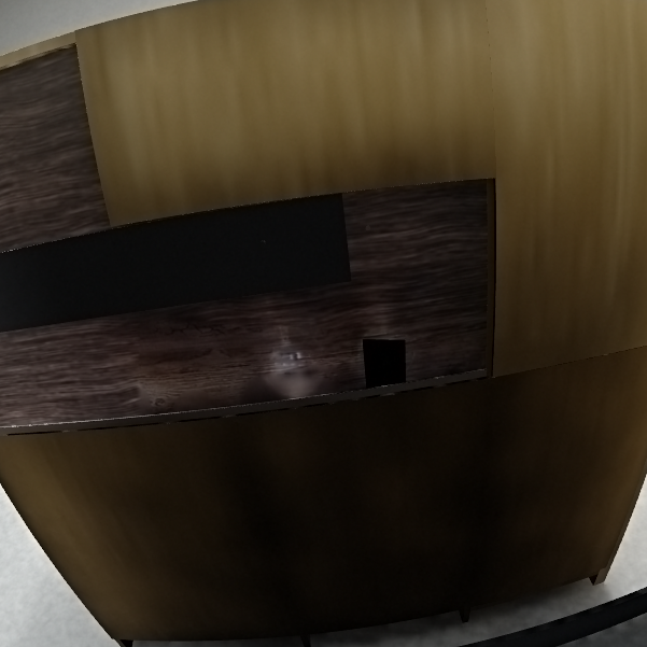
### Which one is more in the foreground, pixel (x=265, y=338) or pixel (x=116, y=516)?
Pixel (x=265, y=338)

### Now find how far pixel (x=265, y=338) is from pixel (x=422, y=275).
Roughly 7.0 in

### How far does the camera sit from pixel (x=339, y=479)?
Roughly 24.7 in

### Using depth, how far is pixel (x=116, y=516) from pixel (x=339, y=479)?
Roughly 12.6 in

